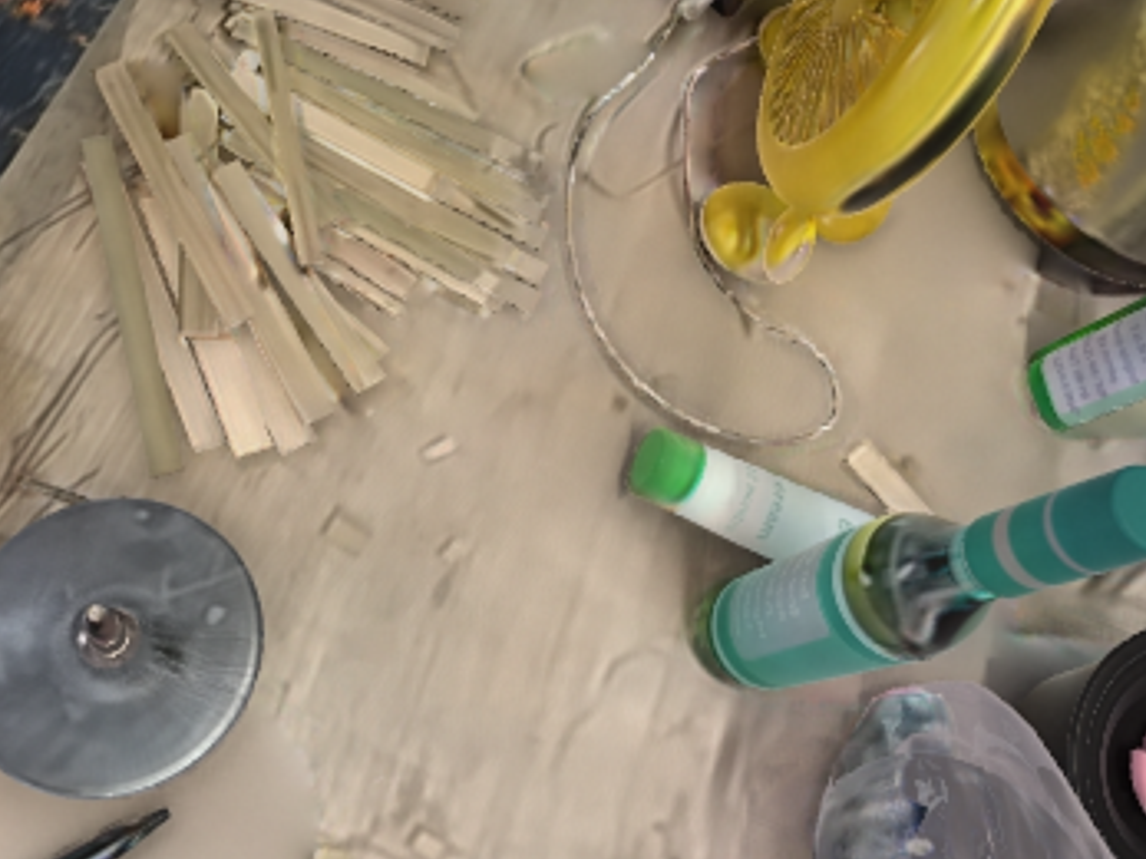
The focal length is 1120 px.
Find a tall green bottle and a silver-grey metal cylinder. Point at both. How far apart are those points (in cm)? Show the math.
Tall green bottle: at (764, 622), depth ~ 43.7 cm
Silver-grey metal cylinder: at (31, 586), depth ~ 38.1 cm
Gap in the image plane ~ 26.2 cm
Depth gap = 43.7 - 38.1 = 5.6 cm
Total distance = sqrt(gap in the image plane**2 + depth gap**2) = sqrt(26.2**2 + 5.6**2) = 26.8 cm
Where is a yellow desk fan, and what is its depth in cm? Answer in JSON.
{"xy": [863, 133], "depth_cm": 45.0}
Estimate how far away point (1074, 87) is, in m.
0.563
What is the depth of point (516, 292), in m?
0.529
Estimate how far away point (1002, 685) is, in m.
0.521
